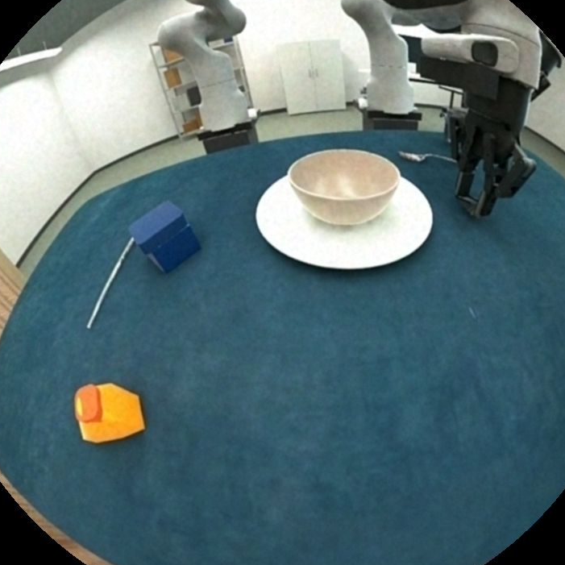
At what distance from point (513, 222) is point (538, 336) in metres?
0.183

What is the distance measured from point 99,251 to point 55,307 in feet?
0.410

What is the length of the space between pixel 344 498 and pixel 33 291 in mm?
600

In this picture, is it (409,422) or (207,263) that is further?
(207,263)

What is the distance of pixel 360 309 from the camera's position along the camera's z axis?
7.69 inches

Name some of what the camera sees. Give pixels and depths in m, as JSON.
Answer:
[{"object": "cream bowl", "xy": [330, 190], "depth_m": 0.286}, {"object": "blue box", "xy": [171, 234], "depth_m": 0.242}, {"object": "yellow toy block", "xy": [105, 417], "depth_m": 0.123}]

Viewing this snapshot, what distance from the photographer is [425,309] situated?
7.21 inches

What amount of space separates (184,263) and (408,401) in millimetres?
260

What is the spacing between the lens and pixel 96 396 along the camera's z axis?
0.408ft

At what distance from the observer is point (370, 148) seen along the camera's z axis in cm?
39.4

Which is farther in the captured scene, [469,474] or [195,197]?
[195,197]

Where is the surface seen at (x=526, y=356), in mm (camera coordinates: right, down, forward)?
(213, 68, 129)

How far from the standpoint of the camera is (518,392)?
0.115 meters

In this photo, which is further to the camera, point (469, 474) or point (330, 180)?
point (330, 180)

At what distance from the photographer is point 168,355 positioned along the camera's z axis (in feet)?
0.643

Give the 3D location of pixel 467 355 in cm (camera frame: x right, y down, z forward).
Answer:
(14.7, 6.0, 15.0)

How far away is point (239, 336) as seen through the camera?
0.199 metres

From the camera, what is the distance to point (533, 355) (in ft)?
0.417
